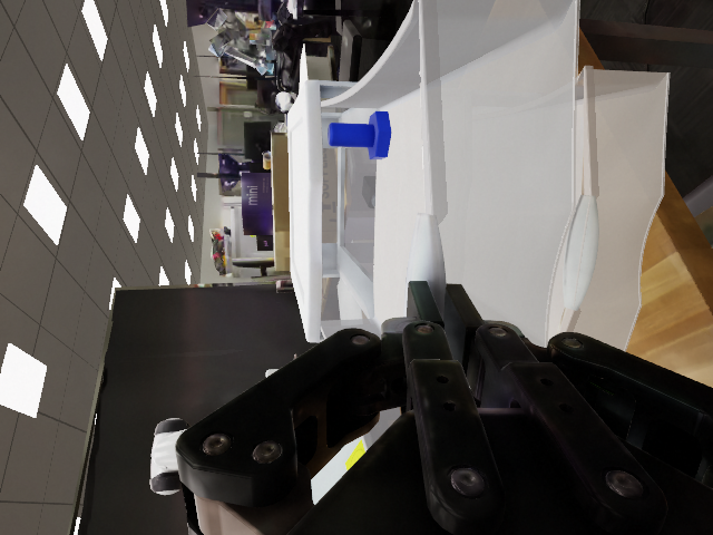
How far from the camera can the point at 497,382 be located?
10.7cm

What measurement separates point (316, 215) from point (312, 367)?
0.33 metres

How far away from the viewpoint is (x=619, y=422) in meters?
0.12

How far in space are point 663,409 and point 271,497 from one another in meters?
0.09

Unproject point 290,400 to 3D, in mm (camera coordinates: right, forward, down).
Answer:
(-14, 92, 29)

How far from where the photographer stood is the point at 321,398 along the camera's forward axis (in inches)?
3.97

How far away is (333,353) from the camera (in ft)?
0.36

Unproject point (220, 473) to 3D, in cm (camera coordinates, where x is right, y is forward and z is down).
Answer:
(-2.4, 7.5, 3.6)

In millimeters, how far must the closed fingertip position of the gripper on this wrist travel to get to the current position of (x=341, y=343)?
64

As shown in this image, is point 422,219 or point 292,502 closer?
point 292,502

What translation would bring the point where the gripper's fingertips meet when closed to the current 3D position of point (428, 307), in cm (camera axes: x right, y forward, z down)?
(-0.6, -2.7, -0.2)

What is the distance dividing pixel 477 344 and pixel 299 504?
6.7cm

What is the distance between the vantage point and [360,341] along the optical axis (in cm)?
11.6

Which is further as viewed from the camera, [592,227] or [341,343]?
[592,227]

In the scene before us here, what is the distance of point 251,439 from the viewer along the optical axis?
82 mm

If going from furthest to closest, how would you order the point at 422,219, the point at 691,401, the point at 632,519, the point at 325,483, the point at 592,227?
the point at 325,483 > the point at 592,227 > the point at 422,219 > the point at 691,401 > the point at 632,519

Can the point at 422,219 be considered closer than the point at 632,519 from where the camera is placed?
No

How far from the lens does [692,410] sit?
0.309ft

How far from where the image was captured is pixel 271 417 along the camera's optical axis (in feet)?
0.29

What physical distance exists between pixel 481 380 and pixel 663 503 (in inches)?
2.37

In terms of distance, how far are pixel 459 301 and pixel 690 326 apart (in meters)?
0.33

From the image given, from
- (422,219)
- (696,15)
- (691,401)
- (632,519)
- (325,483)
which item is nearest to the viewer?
(632,519)

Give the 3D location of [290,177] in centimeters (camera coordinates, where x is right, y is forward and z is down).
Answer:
(-10.7, 69.5, -14.5)

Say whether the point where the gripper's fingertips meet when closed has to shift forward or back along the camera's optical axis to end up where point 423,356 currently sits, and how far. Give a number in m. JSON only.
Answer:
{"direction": "back", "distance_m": 0.060}

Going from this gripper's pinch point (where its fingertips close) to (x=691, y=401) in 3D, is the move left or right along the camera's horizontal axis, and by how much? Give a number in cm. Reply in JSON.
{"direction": "right", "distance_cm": 4.4}

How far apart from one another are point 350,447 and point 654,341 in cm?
46.3

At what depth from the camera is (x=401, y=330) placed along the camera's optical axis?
0.438 ft
